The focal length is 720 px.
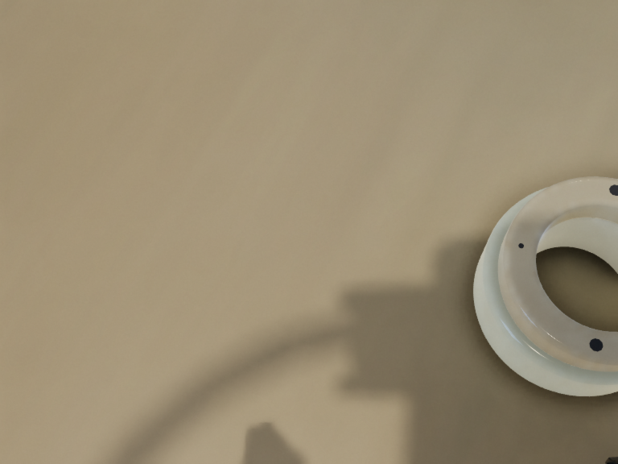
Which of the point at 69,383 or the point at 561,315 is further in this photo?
the point at 69,383

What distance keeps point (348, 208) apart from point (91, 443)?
80 millimetres

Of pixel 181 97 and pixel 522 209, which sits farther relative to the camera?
pixel 181 97

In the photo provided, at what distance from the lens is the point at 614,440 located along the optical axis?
0.498 feet

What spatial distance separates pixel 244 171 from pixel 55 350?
62 millimetres

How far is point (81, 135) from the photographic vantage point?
0.19 meters

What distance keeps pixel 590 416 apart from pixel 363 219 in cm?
6.7

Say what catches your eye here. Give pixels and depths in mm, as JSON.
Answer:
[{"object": "tape core", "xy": [537, 313], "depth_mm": 136}]

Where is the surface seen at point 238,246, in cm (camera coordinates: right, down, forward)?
(-1.7, 0.4, 17.4)

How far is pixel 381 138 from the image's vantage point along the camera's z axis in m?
0.18

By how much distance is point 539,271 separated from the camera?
6.56 inches

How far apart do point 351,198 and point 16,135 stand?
0.298ft

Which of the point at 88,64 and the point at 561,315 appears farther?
the point at 88,64

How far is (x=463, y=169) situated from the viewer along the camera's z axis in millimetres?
178

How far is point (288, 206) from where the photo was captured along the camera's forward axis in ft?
0.58

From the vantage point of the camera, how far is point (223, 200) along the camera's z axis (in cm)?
17.9

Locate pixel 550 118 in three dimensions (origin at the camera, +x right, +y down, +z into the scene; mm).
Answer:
(61, -29, 182)

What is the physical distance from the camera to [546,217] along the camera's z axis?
143 millimetres
